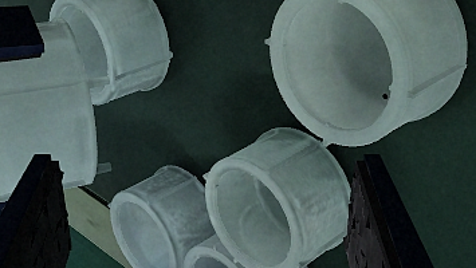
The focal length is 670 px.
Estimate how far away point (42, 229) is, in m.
0.137
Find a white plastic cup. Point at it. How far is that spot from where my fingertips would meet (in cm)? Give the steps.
Where the fingertips would meet: pixel (207, 203), depth ≈ 15.8 cm
White plastic cup: pixel (262, 209), depth ≈ 35.6 cm
Forward = object depth − fingertip depth = 35.6 − 15.8 = 19.8 cm
Right of the fingertips ≈ 2.3 cm
Down from the fingertips ≈ 1.6 cm
Total distance = √(forward² + right² + down²) = √(19.8² + 2.3² + 1.6²) = 20.0 cm
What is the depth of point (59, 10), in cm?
36.7
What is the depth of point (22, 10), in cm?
24.2
